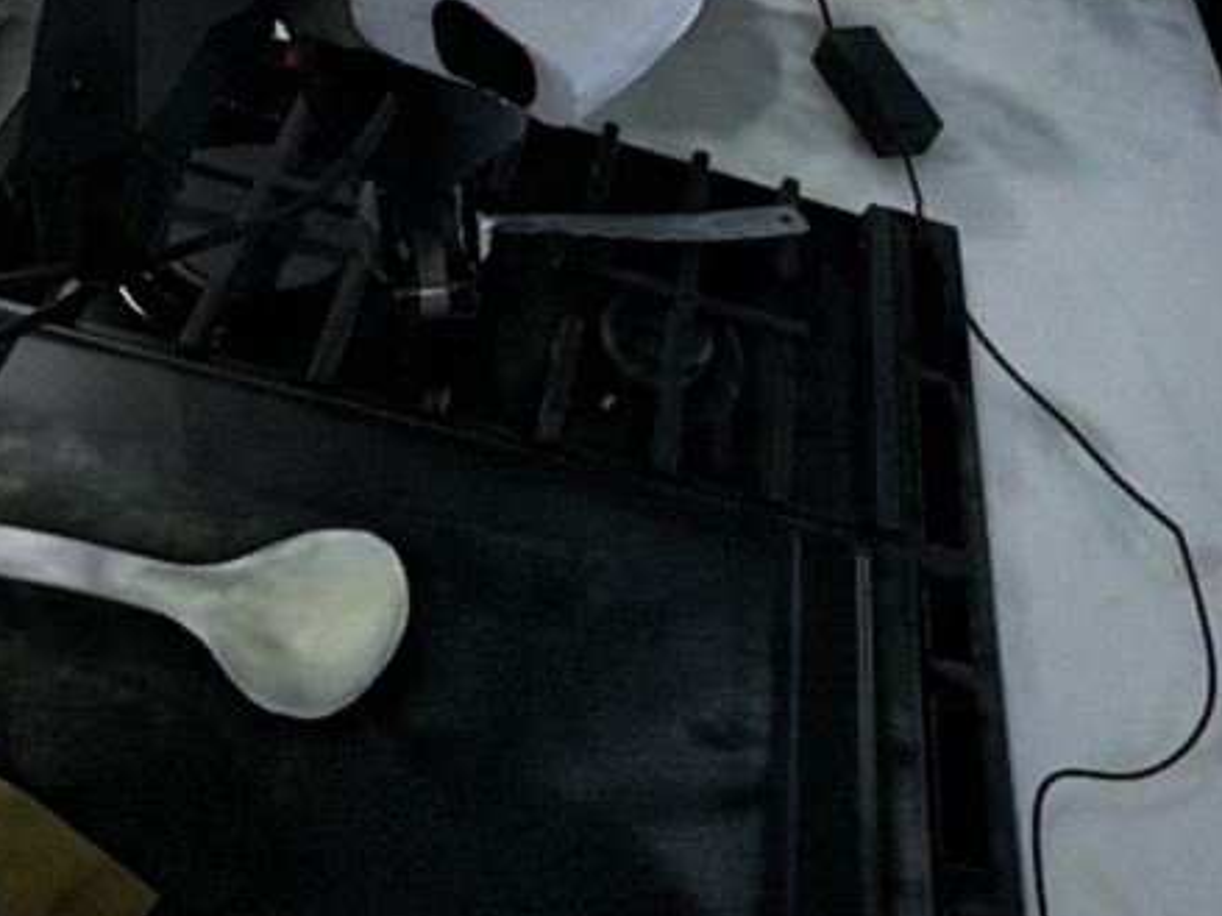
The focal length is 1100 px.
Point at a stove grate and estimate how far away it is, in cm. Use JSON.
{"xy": [352, 285], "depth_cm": 56.2}
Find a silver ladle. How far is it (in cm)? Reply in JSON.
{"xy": [677, 229], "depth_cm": 64.3}
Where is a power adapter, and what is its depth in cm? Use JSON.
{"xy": [883, 98], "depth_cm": 80.0}
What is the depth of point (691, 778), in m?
0.47
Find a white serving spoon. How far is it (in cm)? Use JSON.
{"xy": [285, 638], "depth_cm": 44.9}
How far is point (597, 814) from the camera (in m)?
0.45
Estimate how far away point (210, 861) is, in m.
0.40
